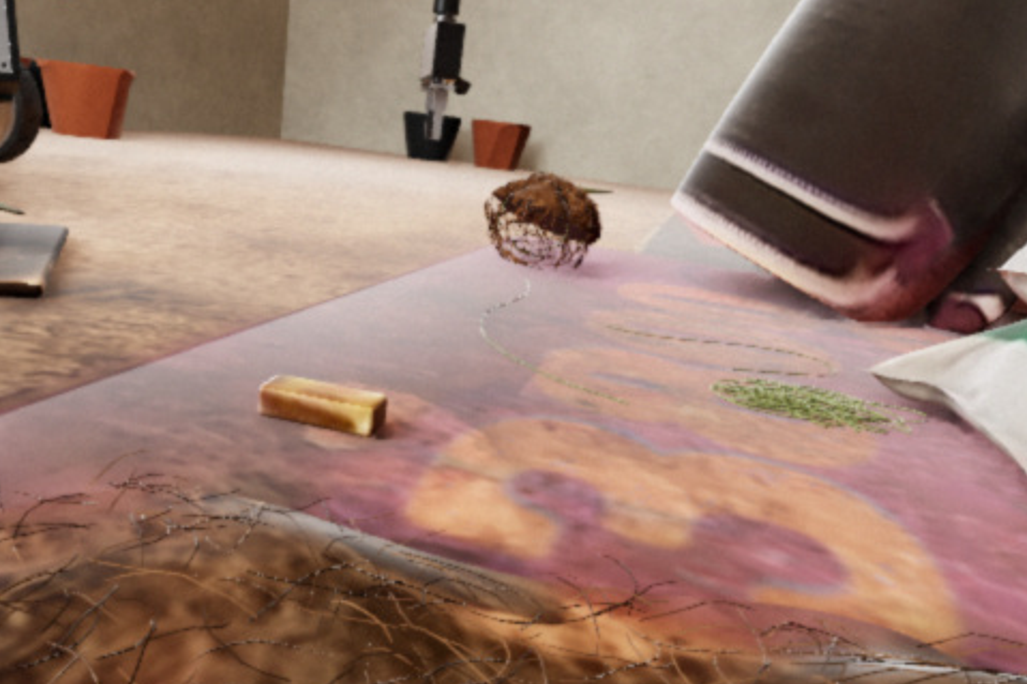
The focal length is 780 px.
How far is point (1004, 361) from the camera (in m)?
0.407
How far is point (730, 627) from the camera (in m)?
0.223
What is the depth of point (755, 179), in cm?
72.7
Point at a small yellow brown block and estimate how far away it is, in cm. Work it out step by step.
Position in the image: (288, 397)
Endpoints: (259, 392), (385, 418)
Apparent size = √((385 - 259)² + (418 - 392)²) = 129 px
Real size ≈ 5.5 cm
Depth = focal length × real size / apparent size = 780 × 5.5 / 129 = 33.3 cm
